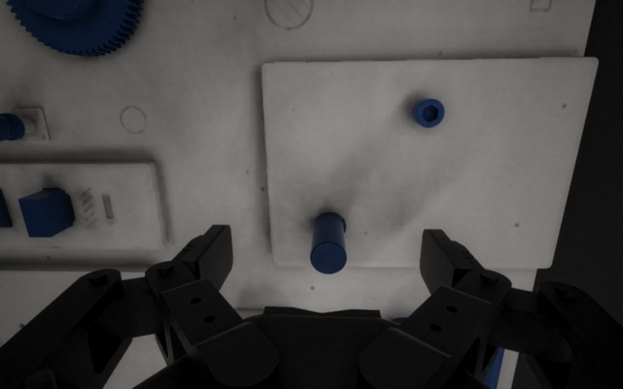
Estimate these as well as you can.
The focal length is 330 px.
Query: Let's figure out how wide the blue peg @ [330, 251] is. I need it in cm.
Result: 1.5 cm
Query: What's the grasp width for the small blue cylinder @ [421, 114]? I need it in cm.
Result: 1.4 cm
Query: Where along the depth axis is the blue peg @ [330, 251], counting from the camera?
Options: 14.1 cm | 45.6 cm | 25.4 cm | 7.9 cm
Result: 14.1 cm
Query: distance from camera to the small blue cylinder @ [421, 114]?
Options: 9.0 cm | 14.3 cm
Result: 14.3 cm
